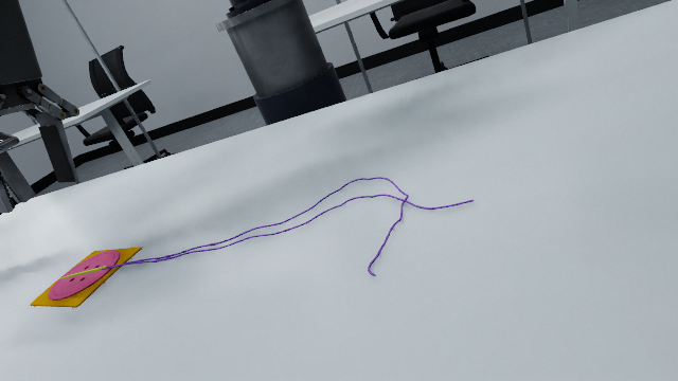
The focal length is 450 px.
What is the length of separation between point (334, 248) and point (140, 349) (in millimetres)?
167

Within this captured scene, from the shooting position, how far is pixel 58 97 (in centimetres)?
46.8

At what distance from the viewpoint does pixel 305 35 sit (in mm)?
844

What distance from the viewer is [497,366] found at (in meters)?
0.216

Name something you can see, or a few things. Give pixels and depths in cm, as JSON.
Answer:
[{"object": "pink button", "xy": [71, 284], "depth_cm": 48.9}]

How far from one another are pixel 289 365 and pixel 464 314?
0.107 meters

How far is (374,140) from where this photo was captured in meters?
0.535

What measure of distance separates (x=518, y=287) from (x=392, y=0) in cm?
185.4

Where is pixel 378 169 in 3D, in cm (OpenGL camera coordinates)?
(4.1, 2.1, -45.8)

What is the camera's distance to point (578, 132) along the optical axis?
0.374m

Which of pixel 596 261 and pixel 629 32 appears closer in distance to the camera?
pixel 596 261

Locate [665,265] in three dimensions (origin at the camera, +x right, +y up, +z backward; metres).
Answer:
(0.168, -0.038, -0.230)

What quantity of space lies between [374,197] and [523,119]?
16.7 cm

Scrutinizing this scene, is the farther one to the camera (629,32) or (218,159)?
(218,159)

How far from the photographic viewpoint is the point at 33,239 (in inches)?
28.32

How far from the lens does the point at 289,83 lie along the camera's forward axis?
2.791ft

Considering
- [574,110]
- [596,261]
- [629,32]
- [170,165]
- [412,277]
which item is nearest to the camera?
[596,261]

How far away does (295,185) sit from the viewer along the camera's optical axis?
1.658 feet
